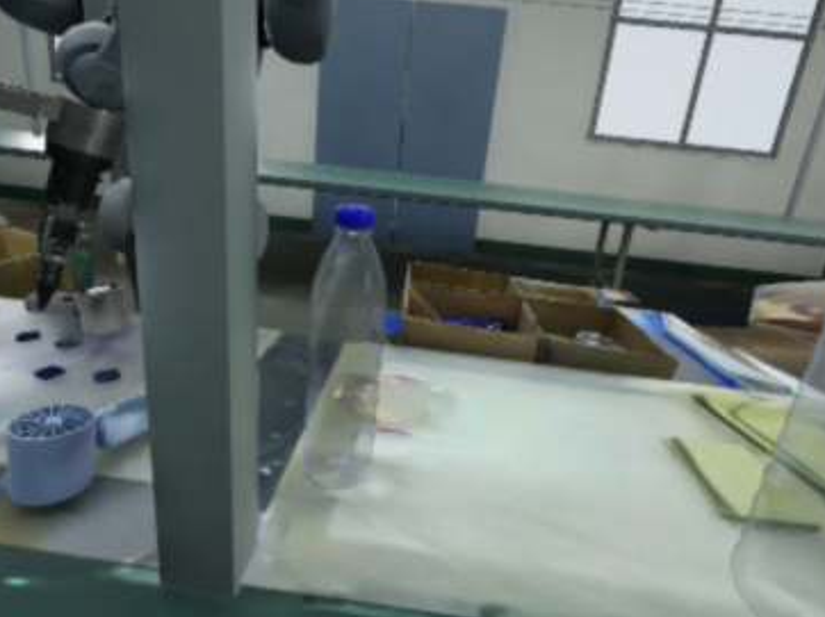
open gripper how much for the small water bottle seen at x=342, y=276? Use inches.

Looks like 2.2 inches.

